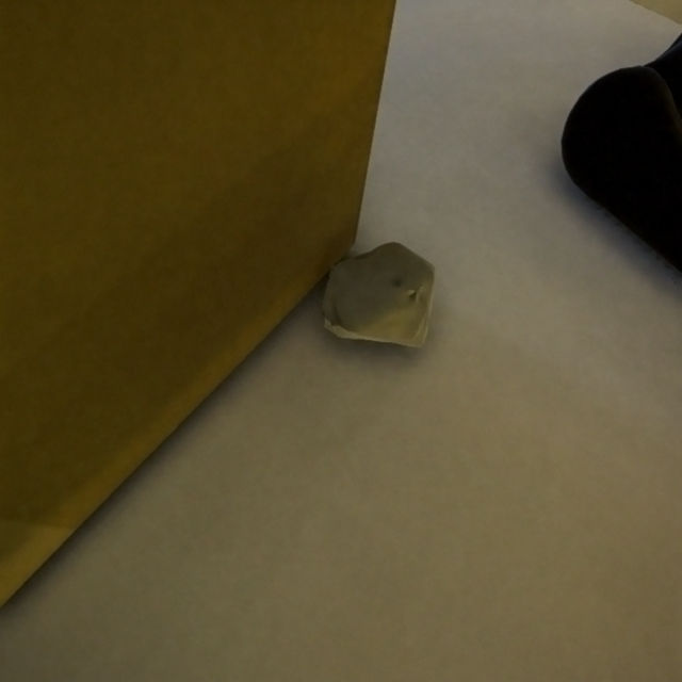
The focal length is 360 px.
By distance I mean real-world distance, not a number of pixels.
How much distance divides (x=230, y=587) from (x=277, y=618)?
0.047 feet

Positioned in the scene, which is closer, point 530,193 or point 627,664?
point 627,664

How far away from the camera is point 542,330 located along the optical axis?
0.491 feet

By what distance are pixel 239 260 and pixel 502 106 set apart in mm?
255

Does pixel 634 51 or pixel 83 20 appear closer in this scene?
pixel 83 20

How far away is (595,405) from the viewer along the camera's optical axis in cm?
13.3

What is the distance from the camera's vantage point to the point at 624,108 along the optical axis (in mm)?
163

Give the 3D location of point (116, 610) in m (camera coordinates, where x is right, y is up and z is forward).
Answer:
(-0.056, -0.067, 0.090)

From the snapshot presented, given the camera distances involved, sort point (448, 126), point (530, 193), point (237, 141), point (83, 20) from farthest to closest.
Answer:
point (448, 126) > point (530, 193) > point (237, 141) > point (83, 20)

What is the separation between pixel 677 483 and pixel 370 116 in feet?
0.51

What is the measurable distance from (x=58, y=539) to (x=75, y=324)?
6.5 centimetres

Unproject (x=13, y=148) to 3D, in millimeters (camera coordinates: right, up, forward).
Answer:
(-38, 22, 42)

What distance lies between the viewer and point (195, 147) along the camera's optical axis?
0.204 ft

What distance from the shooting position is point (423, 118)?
0.23 metres

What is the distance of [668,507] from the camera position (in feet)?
0.38

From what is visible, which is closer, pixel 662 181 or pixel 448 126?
pixel 662 181

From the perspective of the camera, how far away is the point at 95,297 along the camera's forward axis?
62mm

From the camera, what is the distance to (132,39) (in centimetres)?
4.6

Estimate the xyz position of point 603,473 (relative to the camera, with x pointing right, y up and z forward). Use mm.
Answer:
(87, -44, 120)

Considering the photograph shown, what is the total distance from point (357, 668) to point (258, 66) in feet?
0.43

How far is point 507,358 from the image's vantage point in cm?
14.1

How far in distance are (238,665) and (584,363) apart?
150 millimetres

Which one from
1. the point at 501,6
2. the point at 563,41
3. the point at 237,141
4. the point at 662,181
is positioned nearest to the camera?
the point at 237,141
